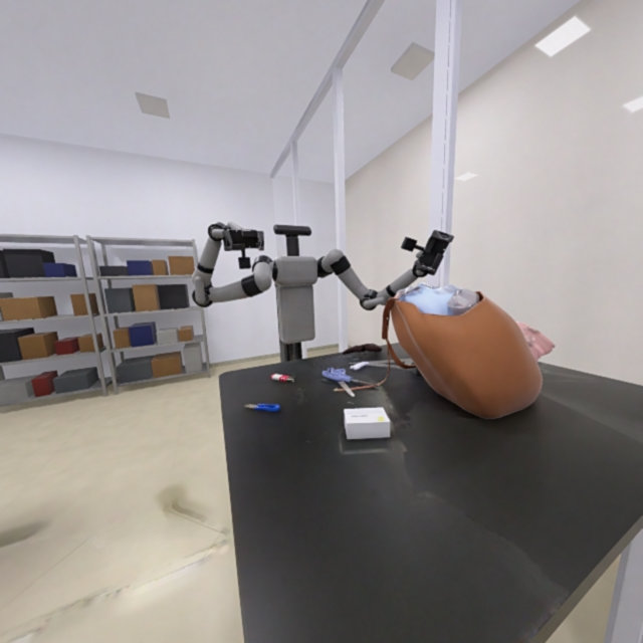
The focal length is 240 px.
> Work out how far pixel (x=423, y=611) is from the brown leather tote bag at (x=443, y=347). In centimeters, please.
37.8 centimetres
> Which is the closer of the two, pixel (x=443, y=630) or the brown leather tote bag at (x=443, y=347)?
Pixel (x=443, y=630)
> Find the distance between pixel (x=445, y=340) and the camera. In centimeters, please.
48.9 centimetres
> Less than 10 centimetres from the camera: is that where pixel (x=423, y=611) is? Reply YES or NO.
NO
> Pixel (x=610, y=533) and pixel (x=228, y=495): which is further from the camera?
Pixel (x=228, y=495)
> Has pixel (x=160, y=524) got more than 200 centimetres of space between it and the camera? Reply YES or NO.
NO
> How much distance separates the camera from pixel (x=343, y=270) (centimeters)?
112.6 centimetres
